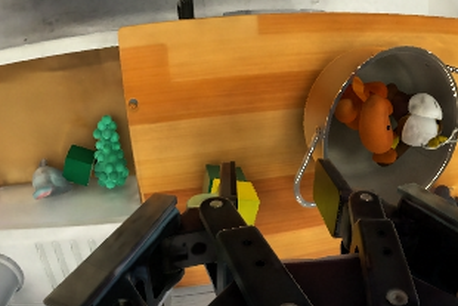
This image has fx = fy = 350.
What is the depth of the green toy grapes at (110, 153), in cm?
36.0
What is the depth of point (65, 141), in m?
0.366
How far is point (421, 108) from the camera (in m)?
0.230
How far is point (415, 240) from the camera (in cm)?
11.2
